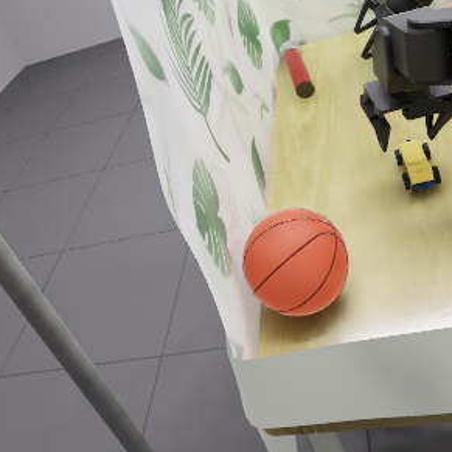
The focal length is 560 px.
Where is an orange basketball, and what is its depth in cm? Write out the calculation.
Position in the image: (295, 281)
Opposite edges: (242, 261), (349, 261)
Size in the image = 349 - 242 = 107 px
Actual size: about 12.8 cm
Depth = focal length * actual size / size in the image = 560 * 12.8 / 107 = 67.0 cm
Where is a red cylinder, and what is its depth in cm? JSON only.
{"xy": [299, 72], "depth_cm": 120.6}
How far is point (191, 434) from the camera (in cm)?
147.7
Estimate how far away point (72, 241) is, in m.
2.424
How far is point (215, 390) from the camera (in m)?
1.563
